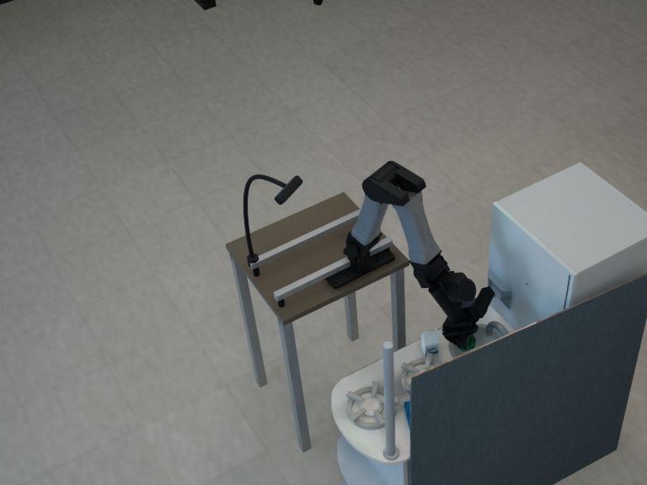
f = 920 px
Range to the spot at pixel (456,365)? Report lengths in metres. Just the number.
2.1

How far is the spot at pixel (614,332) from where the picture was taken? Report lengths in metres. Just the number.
2.4

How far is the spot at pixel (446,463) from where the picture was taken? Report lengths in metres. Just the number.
2.4

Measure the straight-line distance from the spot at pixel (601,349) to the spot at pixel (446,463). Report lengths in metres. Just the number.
0.5

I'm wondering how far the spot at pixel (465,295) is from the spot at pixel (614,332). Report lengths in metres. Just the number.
0.4

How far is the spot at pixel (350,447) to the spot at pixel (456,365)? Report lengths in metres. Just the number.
0.6

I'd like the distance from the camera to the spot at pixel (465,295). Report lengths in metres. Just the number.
2.3

